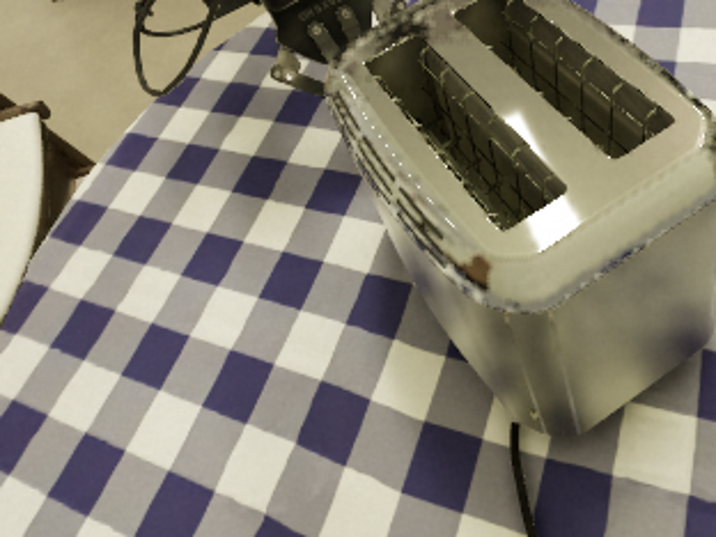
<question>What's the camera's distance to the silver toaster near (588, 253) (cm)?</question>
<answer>roughly 23.9 centimeters</answer>
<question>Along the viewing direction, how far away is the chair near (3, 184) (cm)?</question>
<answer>roughly 96.5 centimeters</answer>
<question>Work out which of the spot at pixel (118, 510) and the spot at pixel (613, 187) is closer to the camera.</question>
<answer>the spot at pixel (613, 187)</answer>
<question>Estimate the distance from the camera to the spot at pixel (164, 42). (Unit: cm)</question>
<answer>roughly 208.8 centimeters</answer>
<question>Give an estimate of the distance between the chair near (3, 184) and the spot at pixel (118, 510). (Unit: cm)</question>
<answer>roughly 68.2 centimeters</answer>
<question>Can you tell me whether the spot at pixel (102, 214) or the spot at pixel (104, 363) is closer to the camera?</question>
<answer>the spot at pixel (104, 363)</answer>
